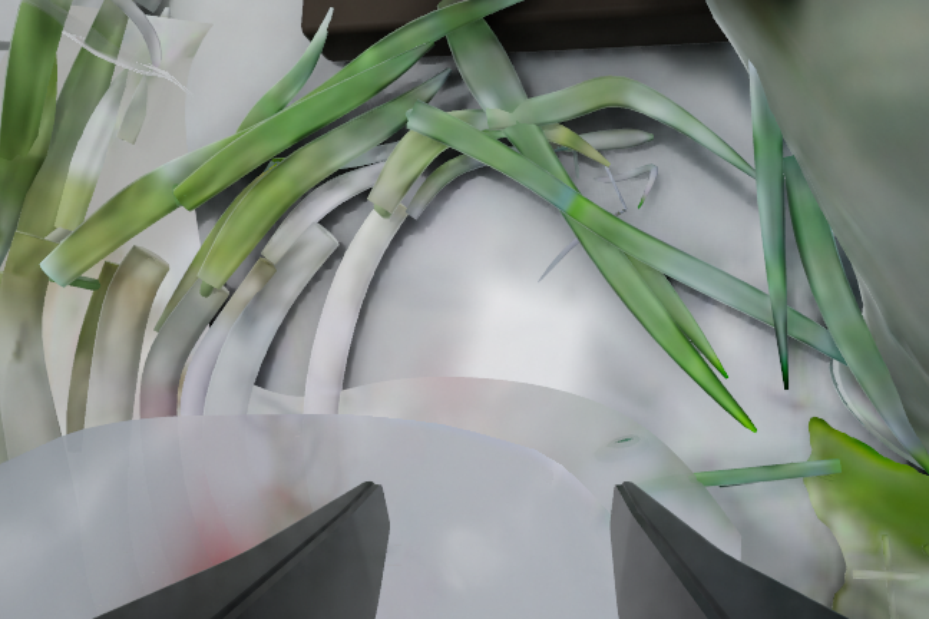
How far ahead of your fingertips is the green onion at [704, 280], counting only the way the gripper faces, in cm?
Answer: Something like 11.3 centimetres.
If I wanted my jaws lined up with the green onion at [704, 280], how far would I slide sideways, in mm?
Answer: Roughly 59 millimetres right for the green onion at [704, 280].
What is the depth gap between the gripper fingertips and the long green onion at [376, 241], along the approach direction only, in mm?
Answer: Roughly 141 millimetres.
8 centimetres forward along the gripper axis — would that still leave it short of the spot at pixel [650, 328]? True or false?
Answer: true
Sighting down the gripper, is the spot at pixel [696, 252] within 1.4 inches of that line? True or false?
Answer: false
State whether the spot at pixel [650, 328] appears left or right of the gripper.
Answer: I'd say right.
